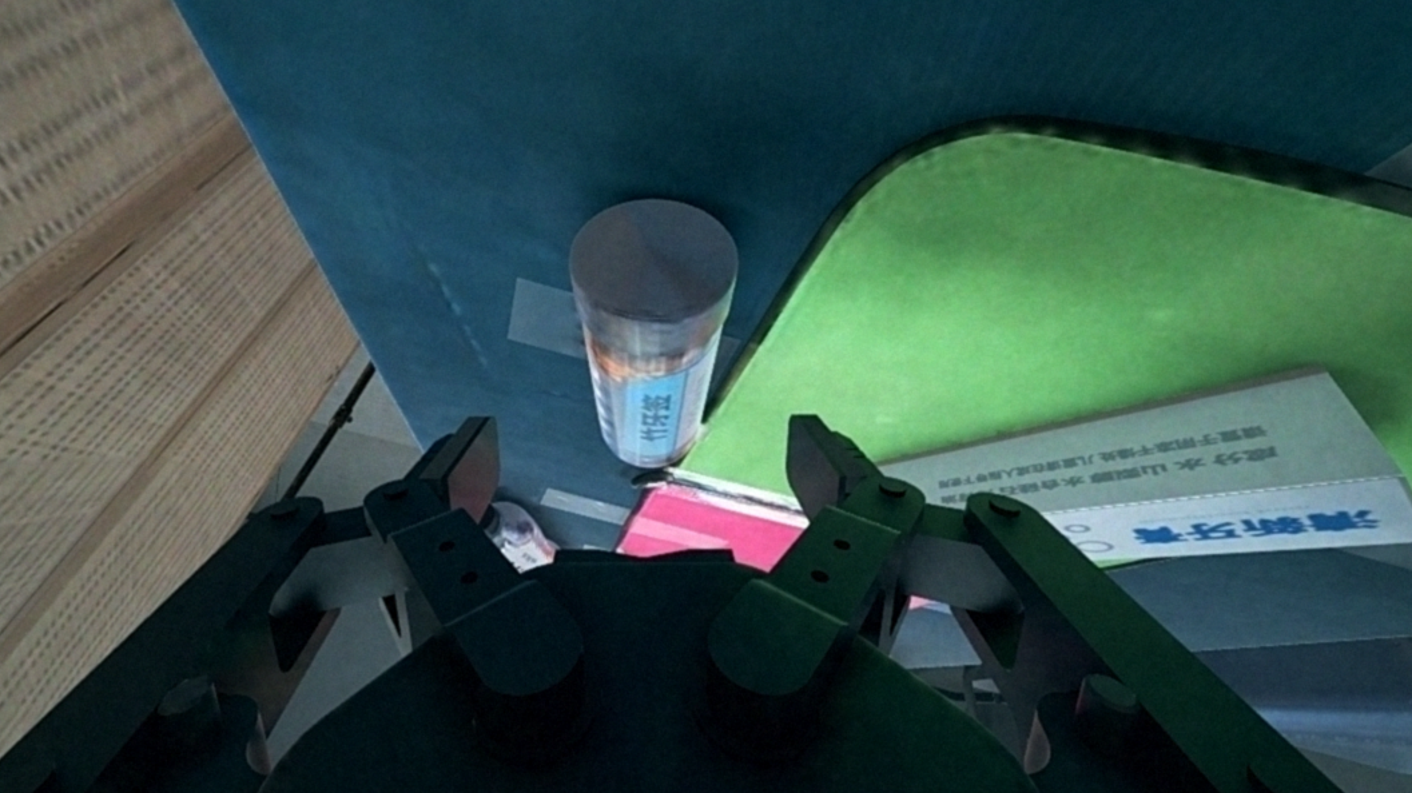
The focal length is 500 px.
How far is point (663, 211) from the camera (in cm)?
16.9
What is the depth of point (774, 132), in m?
0.148
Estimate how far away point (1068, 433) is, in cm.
21.7
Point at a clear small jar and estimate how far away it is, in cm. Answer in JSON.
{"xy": [669, 394], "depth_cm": 18.0}
